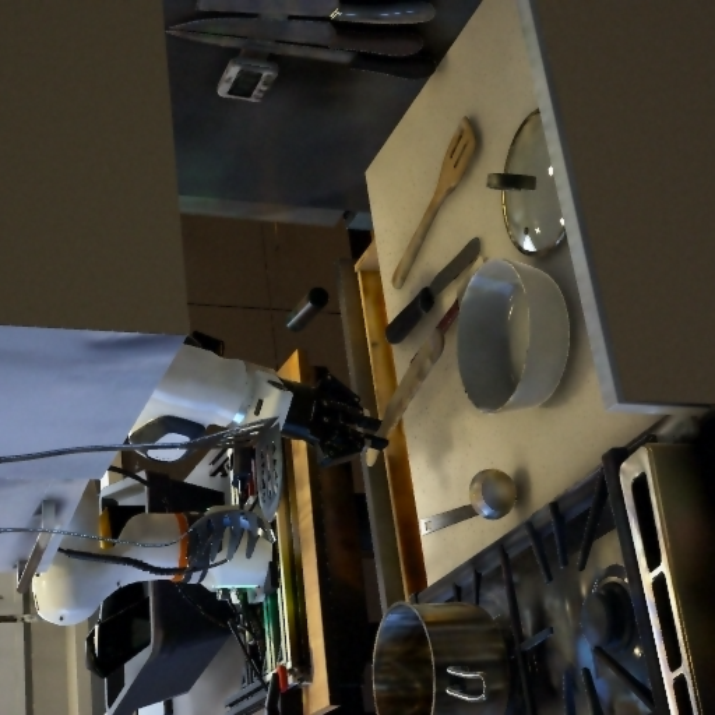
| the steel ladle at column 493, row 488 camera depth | 1.6 m |
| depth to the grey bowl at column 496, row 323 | 1.7 m |
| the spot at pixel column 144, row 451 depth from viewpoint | 1.8 m |
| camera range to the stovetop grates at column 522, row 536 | 1.5 m |
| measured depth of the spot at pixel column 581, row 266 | 1.3 m |
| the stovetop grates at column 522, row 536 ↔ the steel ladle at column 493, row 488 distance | 0.1 m |
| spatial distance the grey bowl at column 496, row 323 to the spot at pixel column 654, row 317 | 0.4 m |
